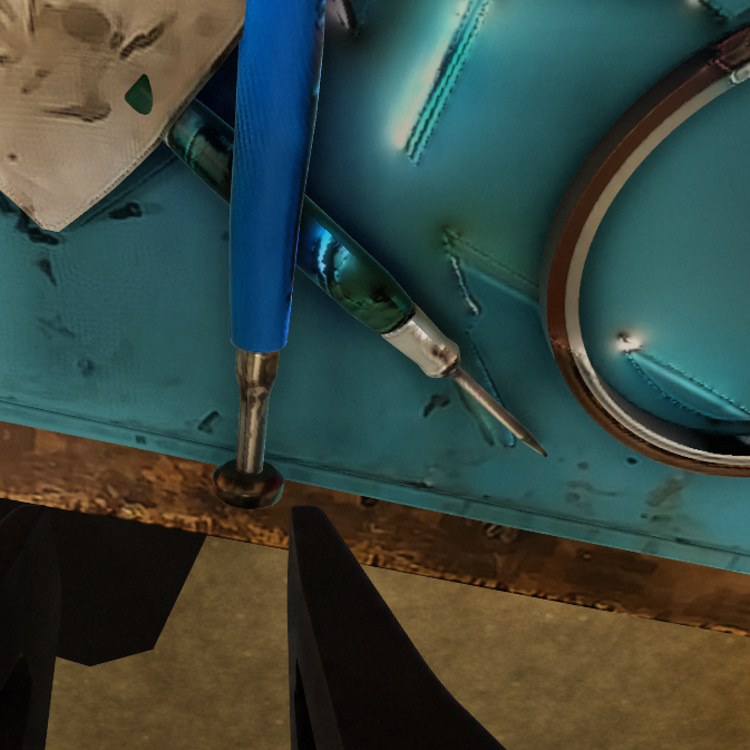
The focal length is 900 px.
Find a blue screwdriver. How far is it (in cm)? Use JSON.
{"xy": [285, 50], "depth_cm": 13.2}
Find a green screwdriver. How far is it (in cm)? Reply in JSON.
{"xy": [402, 321], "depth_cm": 16.4}
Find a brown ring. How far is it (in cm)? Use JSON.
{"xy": [584, 193], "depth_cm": 15.0}
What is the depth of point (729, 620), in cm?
21.6
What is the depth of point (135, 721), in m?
1.54
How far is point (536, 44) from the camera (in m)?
0.15
